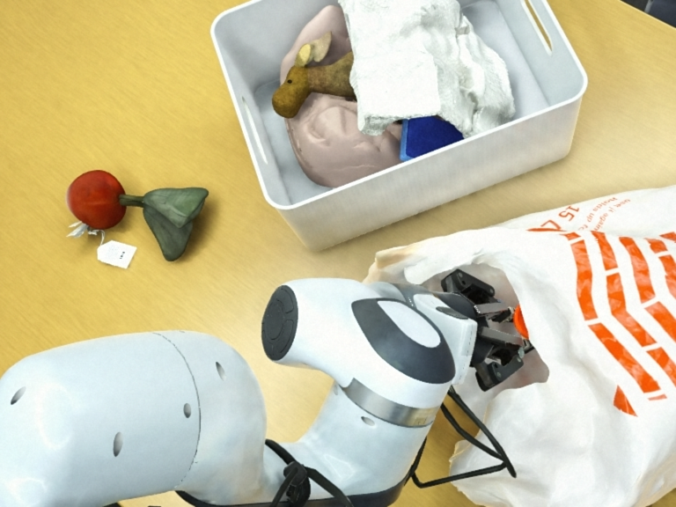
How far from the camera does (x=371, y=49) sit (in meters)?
1.115

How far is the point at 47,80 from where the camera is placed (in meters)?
1.401

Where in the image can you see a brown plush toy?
(288, 106)

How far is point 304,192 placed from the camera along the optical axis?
1241mm

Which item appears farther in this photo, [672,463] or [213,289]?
[213,289]

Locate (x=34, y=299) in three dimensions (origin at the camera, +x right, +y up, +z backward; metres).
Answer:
(-0.403, -0.061, -1.260)

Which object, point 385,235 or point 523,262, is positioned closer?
point 523,262

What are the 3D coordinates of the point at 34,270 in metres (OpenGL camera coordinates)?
(-0.409, -0.023, -1.278)

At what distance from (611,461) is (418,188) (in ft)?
1.251

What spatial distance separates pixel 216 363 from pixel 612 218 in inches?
23.62

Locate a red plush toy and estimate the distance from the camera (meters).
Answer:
(163, 219), 1.230 meters

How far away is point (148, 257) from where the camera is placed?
4.110 ft

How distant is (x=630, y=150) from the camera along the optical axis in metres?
1.182

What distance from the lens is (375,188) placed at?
1.091m

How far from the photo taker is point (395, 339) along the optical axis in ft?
2.626

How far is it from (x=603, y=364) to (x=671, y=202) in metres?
0.231

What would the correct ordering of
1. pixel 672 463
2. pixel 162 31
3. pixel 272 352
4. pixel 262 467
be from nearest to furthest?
pixel 262 467, pixel 272 352, pixel 672 463, pixel 162 31

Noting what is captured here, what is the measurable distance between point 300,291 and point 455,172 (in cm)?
35.6

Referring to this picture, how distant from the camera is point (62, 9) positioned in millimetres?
1449
